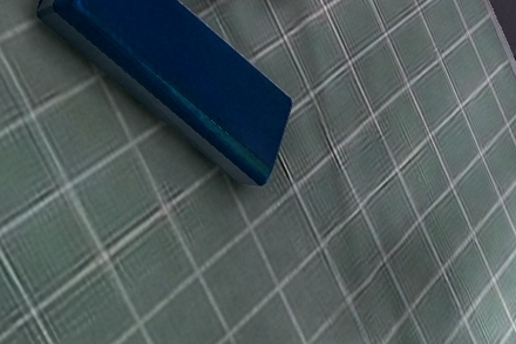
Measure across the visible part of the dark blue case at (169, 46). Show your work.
Actual span ≈ 5.3 cm
Endpoints: (131, 93), (196, 15)
Apparent span = sqrt((196 - 131)^2 + (93 - 15)^2) = 102 px
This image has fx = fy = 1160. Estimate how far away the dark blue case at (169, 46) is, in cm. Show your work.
Distance = focal length * actual span / apparent span = 1160 * 5.3 / 102 = 60.3 cm
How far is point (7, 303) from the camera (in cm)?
52.0
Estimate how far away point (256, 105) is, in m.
0.627
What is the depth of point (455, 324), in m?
0.778
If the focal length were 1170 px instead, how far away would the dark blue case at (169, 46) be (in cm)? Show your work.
Distance = focal length * actual span / apparent span = 1170 * 5.3 / 102 = 60.8 cm
